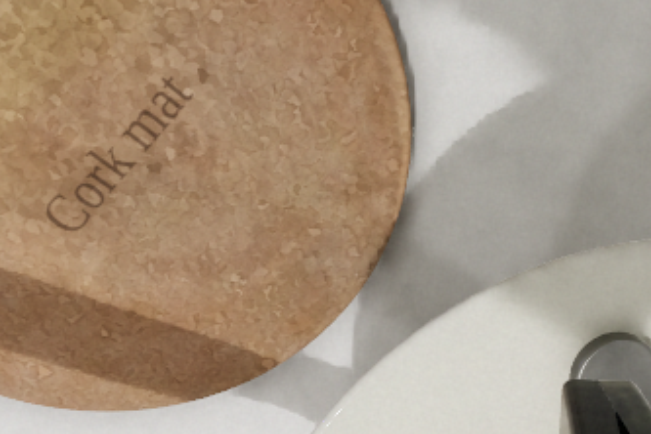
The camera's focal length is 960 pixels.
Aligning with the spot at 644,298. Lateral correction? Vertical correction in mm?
right by 22 mm, up by 3 mm
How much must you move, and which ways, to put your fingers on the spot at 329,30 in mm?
left by 58 mm, up by 60 mm, forward by 145 mm
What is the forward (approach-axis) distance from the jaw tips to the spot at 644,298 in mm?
64 mm
